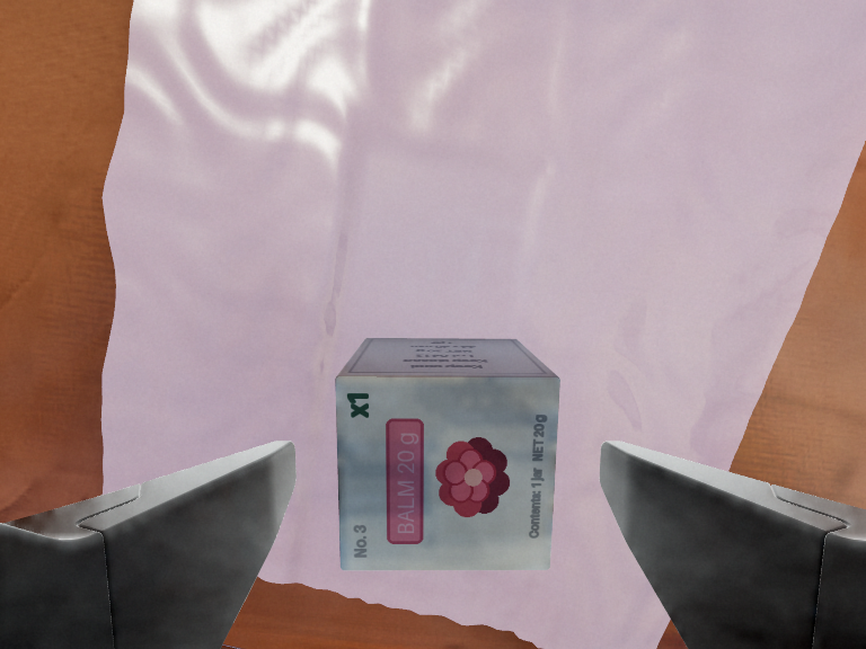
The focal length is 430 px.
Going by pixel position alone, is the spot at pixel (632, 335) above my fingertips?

yes

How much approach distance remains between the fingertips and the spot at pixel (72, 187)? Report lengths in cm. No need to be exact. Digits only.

3

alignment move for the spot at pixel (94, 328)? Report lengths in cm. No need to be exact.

left: 10, up: 3

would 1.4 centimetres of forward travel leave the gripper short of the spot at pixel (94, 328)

yes

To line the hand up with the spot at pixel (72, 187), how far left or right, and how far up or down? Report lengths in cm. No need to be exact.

left: 11, up: 7

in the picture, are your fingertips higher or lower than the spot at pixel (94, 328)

lower

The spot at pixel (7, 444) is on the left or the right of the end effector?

left

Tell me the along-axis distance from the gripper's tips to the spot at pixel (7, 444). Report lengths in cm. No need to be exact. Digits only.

3

